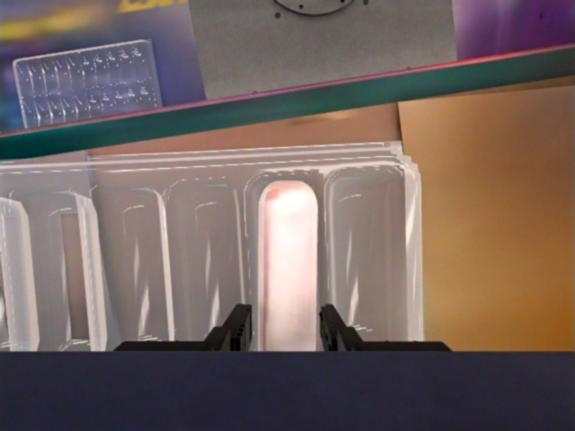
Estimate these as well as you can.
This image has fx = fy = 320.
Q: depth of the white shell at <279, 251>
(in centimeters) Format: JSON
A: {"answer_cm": 15.7}
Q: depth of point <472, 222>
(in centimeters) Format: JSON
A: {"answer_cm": 19.3}
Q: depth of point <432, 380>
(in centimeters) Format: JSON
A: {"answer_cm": 6.1}
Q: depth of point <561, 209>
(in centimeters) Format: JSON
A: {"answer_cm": 19.2}
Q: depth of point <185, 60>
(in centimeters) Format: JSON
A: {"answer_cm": 98.7}
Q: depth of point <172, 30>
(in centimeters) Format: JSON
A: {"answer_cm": 98.2}
